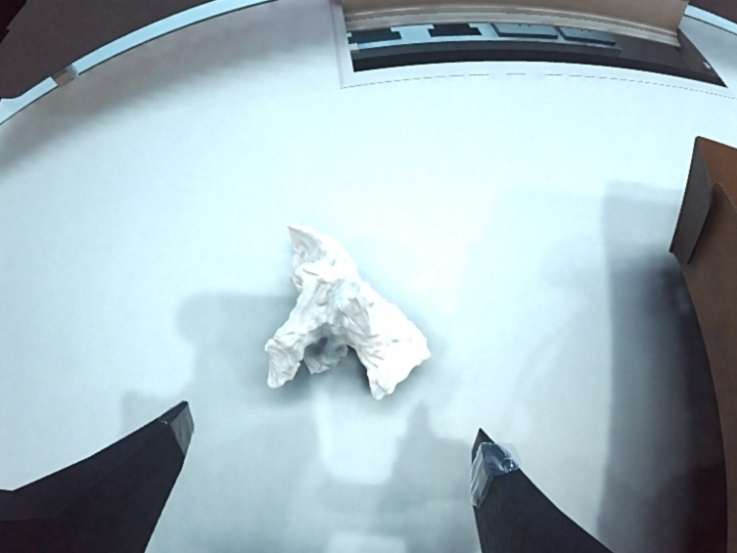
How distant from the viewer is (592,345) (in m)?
0.15

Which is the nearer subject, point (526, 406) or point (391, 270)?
point (526, 406)

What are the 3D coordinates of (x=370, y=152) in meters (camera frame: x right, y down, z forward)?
(0.001, -0.068, 0.196)

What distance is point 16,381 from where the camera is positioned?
0.541 ft

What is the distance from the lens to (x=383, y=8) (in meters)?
0.26

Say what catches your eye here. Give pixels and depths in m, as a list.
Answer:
- crumpled white paper (393, 343): 0.134 m

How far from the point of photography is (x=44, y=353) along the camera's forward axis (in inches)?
6.70

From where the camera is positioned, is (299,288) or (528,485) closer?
(528,485)

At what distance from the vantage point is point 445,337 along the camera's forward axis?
15.9 cm

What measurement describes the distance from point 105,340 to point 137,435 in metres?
0.13

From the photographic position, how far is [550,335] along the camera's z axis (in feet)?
0.51

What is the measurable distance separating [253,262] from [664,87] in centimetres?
33.8

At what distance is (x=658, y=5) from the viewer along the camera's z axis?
22.4 centimetres

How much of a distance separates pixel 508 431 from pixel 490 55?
23.7 centimetres

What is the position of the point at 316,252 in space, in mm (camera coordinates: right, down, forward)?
(-20, -9, 140)

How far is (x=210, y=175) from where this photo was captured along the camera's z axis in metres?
0.20

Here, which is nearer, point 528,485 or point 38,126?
point 528,485

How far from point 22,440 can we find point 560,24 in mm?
540
